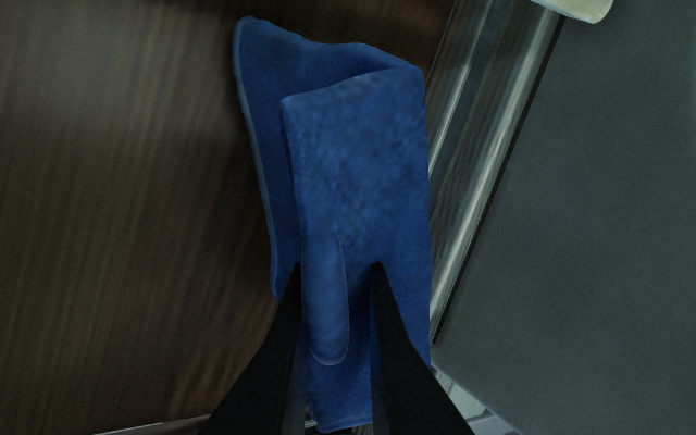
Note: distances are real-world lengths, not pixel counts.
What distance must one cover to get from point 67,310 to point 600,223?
16.6 centimetres

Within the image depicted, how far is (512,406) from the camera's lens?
0.791 feet

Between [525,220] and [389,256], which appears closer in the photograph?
[389,256]

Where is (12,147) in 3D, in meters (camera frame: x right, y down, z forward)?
(-0.084, -0.018, 0.174)

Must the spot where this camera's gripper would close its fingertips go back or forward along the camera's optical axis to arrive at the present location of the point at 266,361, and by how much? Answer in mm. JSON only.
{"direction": "back", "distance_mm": 32}

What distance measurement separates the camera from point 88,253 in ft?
0.656

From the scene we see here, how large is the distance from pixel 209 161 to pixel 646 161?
0.134m

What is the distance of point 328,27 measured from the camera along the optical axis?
0.222 meters

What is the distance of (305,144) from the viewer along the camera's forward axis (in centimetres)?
14.4

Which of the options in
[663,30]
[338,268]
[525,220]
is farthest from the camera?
[525,220]

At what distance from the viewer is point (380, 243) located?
165 millimetres

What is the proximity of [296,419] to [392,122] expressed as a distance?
0.067 metres

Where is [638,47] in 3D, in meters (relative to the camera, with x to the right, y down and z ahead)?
(0.090, -0.053, 0.215)

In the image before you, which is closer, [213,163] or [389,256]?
[389,256]

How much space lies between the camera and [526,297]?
0.239m

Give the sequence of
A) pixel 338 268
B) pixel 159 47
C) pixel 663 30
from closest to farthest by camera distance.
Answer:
pixel 338 268 → pixel 159 47 → pixel 663 30

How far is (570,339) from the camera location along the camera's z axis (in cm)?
22.7

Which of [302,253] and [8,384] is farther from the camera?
[8,384]

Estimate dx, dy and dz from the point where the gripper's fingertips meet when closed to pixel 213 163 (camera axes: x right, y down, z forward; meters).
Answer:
(-0.040, -0.032, 0.043)

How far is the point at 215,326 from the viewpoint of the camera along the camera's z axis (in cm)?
24.4

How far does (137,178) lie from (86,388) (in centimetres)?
7.2

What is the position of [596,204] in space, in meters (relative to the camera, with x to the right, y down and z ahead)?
(0.080, -0.004, 0.223)

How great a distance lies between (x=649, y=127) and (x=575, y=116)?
25 millimetres

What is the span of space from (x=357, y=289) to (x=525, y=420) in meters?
0.104

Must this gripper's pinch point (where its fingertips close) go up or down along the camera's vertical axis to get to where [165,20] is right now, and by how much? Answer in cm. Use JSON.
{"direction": "up", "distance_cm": 6.8}

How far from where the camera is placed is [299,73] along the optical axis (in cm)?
17.1

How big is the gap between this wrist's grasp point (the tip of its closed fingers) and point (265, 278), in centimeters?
8.4
